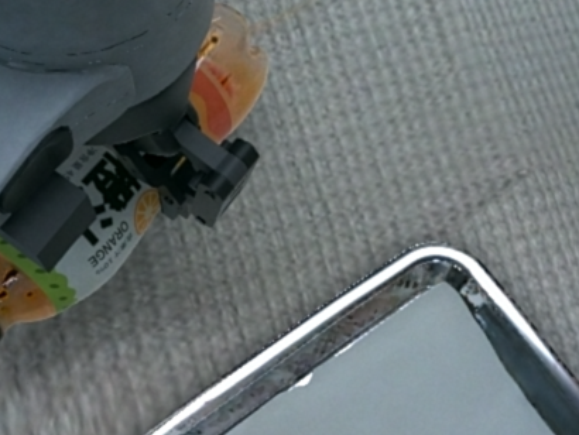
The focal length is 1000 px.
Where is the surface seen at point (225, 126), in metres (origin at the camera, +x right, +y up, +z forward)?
(-0.031, 0.044, 0.486)

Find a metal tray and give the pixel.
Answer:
[350, 318]

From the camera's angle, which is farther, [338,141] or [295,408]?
[338,141]

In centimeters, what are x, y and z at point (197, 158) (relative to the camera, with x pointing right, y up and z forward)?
(-3.6, 2.3, 39.0)

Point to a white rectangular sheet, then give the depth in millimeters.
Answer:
(414,422), 532 millimeters

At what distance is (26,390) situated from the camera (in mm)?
515

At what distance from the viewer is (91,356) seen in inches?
20.64

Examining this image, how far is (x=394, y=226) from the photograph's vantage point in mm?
567

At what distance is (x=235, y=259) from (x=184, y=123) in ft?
0.564

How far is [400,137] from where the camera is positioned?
583mm

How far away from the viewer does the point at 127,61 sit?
0.288 metres

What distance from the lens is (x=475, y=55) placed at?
1.984 feet

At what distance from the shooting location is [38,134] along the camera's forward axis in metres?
0.284

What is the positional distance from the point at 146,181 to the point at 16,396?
165 mm

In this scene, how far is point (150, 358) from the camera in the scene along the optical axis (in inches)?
20.78

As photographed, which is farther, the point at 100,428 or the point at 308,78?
the point at 308,78

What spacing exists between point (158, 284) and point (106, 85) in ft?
0.866

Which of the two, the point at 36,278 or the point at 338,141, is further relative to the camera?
the point at 338,141

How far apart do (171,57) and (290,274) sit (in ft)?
0.857
